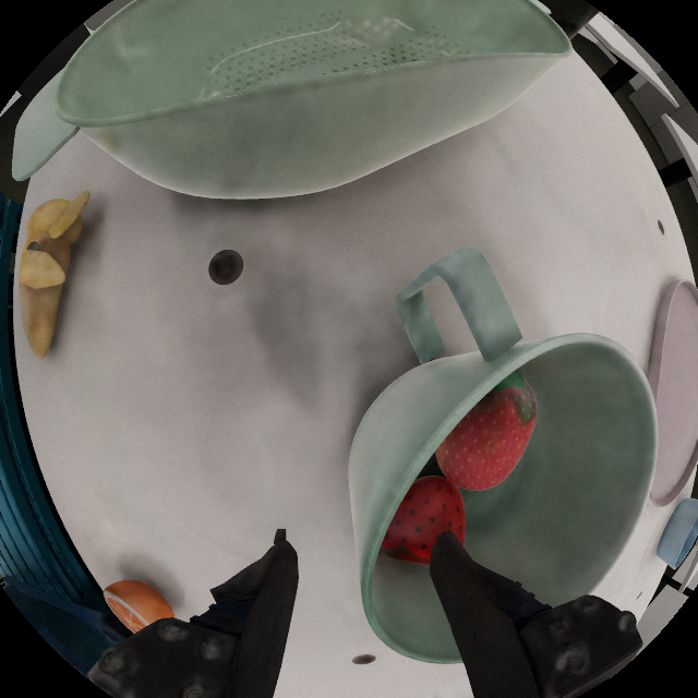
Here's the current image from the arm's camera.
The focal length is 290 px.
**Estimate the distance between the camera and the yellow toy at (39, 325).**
Around 10.3 centimeters

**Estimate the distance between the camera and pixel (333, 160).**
Around 8.2 centimeters

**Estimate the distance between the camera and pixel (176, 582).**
Around 12.6 centimeters

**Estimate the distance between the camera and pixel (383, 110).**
Around 6.1 centimeters

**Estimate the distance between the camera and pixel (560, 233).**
Around 15.4 centimeters

